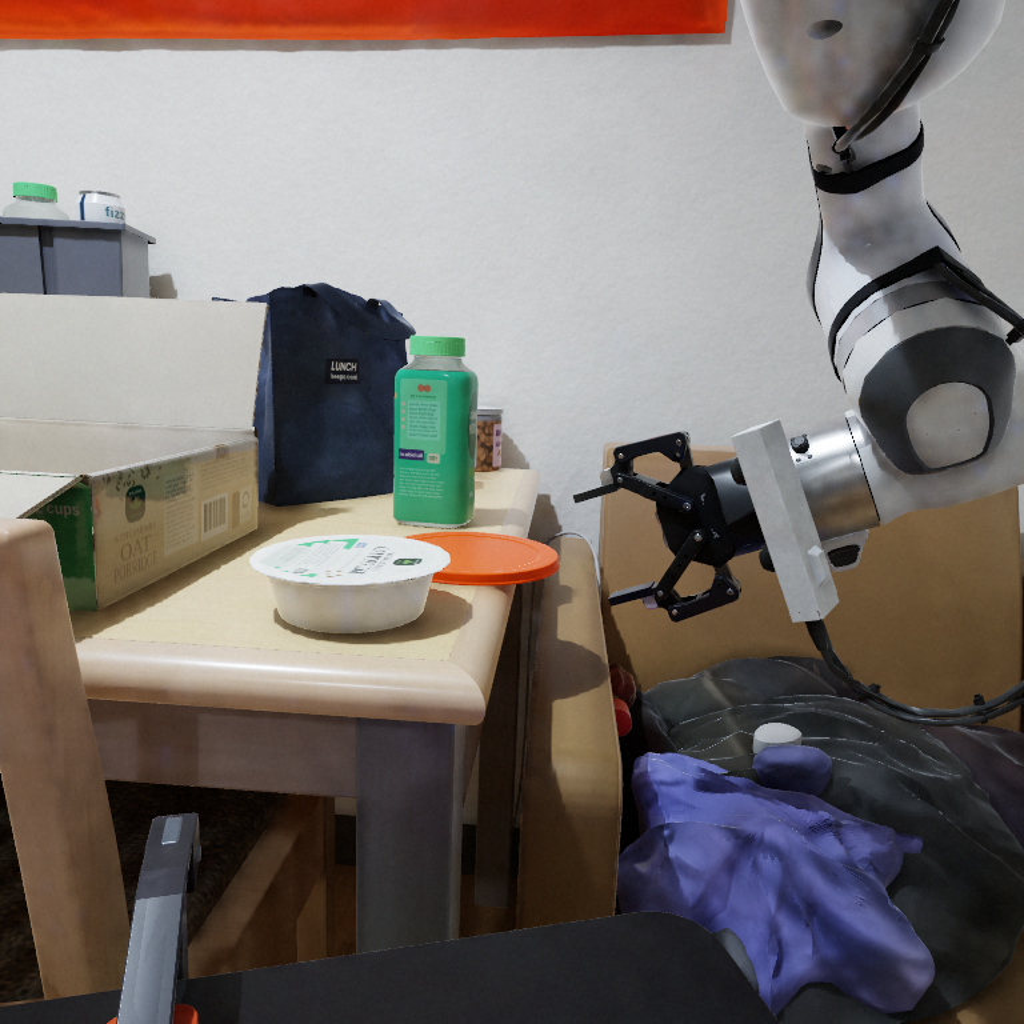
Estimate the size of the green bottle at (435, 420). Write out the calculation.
Real span ≈ 17.9 cm
Edge pixels: (434, 527), (437, 356)
Apparent span = √((437 - 434)² + (527 - 356)²) = 171 px
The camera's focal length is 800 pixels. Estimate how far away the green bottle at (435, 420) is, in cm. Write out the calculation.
Depth = focal length × real span / apparent span = 800 × 17.9 / 171 = 83.7 cm
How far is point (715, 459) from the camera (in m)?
1.132
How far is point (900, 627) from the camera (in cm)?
108.6
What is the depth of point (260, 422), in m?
0.948
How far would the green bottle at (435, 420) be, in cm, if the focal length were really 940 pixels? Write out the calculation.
Depth = focal length × real span / apparent span = 940 × 17.9 / 171 = 98.4 cm
